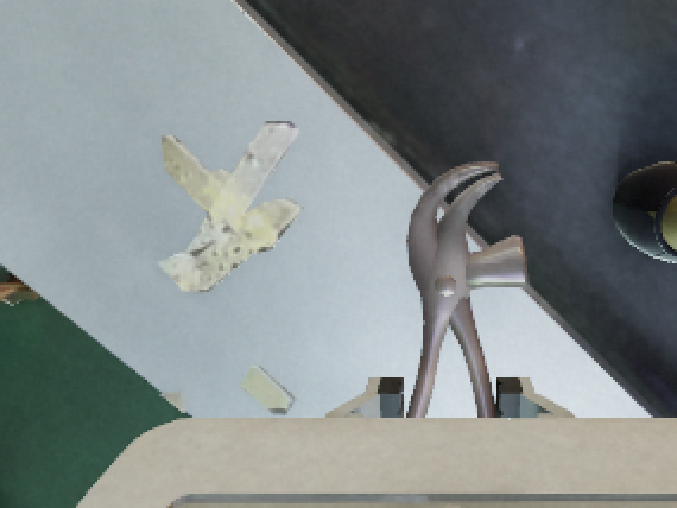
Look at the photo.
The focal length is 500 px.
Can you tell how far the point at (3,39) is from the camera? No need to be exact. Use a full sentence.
The range from the camera to the point at (3,39) is 0.33 meters.
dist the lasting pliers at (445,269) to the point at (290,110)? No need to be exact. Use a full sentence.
The actual distance between the lasting pliers at (445,269) and the point at (290,110) is close to 0.16 meters.
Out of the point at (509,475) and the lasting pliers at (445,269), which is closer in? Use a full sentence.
Between the point at (509,475) and the lasting pliers at (445,269), the lens is nearest to the point at (509,475).
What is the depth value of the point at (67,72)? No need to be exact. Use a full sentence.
The distance between the camera and the point at (67,72) comes out to 0.33 meters.
